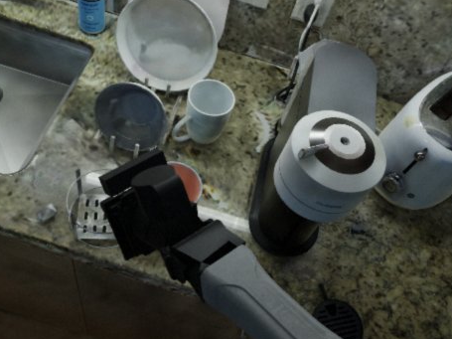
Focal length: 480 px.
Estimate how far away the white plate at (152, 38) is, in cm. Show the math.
Real size: about 21.0 cm
Opposite edges: (133, 74), (200, 7)
Size in the image = sqrt((200 - 133)^2 + (74 - 7)^2) = 95 px
Depth = focal length * real size / size in the image = 480 * 21.0 / 95 = 106.1 cm
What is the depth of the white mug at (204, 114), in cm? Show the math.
Real size: about 13.5 cm
Opposite edges: (194, 141), (218, 80)
Size in the image = sqrt((218 - 194)^2 + (141 - 80)^2) = 66 px
Depth = focal length * real size / size in the image = 480 * 13.5 / 66 = 98.2 cm
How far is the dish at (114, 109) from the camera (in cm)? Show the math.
Real size: about 14.0 cm
Opposite edges: (94, 116), (166, 116)
Size in the image = 166 - 94 = 72 px
Depth = focal length * real size / size in the image = 480 * 14.0 / 72 = 93.3 cm
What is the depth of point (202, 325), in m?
1.078
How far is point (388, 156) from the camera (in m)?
0.934
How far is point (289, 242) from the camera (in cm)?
86.6
